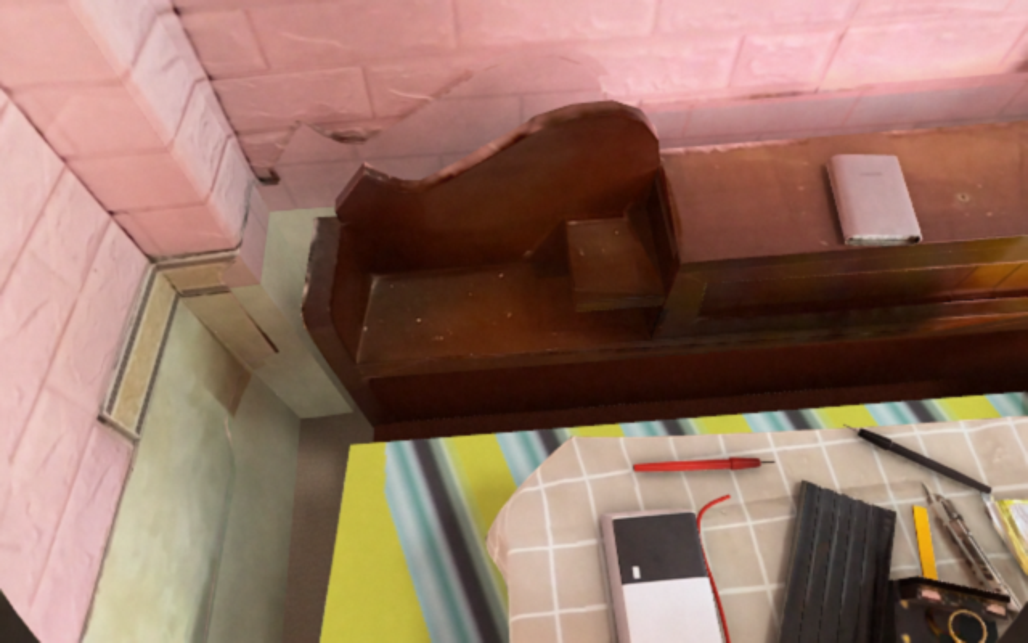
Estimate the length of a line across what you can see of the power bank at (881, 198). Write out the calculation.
Physical size ~ 6.6 cm
Opposite edges: (837, 209), (907, 192)
Apparent size = sqrt((907 - 837)**2 + (209 - 192)**2) = 72 px
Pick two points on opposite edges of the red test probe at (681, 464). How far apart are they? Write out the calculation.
Physical size ~ 9.9 cm
Opposite edges: (633, 465), (761, 463)
Apparent size = sqrt((761 - 633)**2 + (465 - 463)**2) = 128 px
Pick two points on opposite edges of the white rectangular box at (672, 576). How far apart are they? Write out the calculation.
Physical size ~ 6.8 cm
Opposite edges: (610, 586), (706, 571)
Apparent size = sqrt((706 - 610)**2 + (586 - 571)**2) = 97 px
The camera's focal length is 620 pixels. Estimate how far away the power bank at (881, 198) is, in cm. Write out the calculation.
Depth = focal length * physical size / apparent size = 620 * 6.6 / 72 = 56.8 cm
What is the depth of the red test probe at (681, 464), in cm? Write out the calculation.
Depth = focal length * physical size / apparent size = 620 * 9.9 / 128 = 48.0 cm
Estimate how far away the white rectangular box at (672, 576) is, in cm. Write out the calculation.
Depth = focal length * physical size / apparent size = 620 * 6.8 / 97 = 43.5 cm
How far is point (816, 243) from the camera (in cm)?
57.6
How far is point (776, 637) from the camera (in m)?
0.432
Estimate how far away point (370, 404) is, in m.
0.819
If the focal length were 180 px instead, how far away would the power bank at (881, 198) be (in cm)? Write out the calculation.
Depth = focal length * physical size / apparent size = 180 * 6.6 / 72 = 16.5 cm
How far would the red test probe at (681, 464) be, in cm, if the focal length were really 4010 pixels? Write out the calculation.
Depth = focal length * physical size / apparent size = 4010 * 9.9 / 128 = 310.1 cm
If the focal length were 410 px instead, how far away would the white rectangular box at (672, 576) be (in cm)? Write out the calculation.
Depth = focal length * physical size / apparent size = 410 * 6.8 / 97 = 28.7 cm
